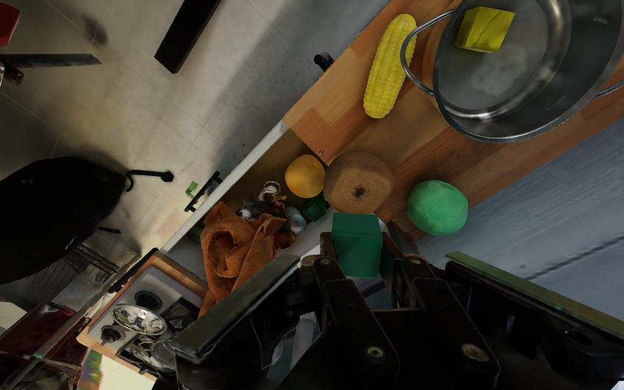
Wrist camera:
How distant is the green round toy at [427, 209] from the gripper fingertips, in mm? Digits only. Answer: 159
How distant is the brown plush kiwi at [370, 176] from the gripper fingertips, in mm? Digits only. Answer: 119
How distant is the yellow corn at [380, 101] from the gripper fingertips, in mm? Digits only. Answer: 157
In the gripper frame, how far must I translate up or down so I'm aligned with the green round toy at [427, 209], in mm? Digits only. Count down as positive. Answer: 15
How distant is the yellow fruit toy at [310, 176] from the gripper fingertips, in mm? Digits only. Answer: 222
